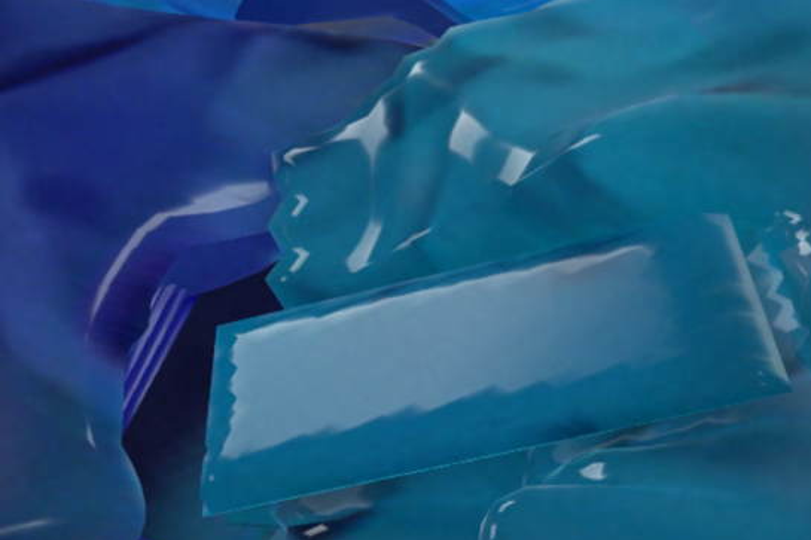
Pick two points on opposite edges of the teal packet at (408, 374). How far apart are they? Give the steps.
Actual span ≈ 7.0 cm
Endpoints: (208, 417), (760, 299)
Span in the image = √((760 − 208)² + (417 − 299)²) = 564 px
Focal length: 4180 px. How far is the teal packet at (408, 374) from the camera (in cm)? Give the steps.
Depth = focal length × actual span ÷ span in the image = 4180 × 7.0 ÷ 564 = 51.9 cm
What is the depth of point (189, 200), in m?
0.551
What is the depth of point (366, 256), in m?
0.541
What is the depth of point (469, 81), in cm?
55.9
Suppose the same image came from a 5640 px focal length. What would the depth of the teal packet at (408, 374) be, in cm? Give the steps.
Depth = focal length × actual span ÷ span in the image = 5640 × 7.0 ÷ 564 = 70.0 cm
